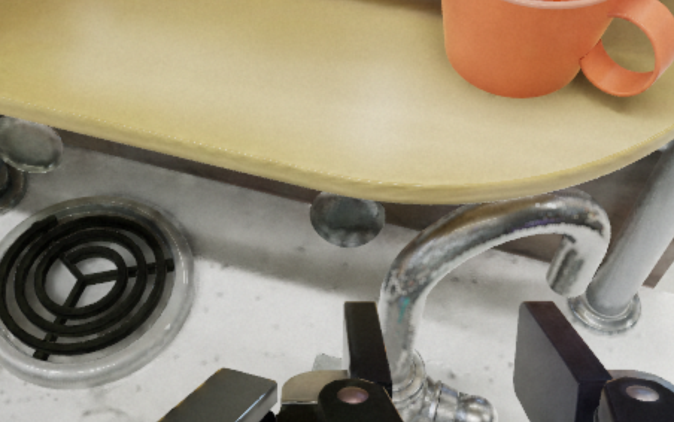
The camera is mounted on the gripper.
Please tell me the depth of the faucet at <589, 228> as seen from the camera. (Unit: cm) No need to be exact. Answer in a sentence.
It's about 31 cm away.
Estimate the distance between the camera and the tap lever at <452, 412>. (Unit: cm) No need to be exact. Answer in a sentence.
It's 39 cm away.
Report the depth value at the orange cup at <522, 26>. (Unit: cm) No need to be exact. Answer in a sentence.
I'd say 22 cm.
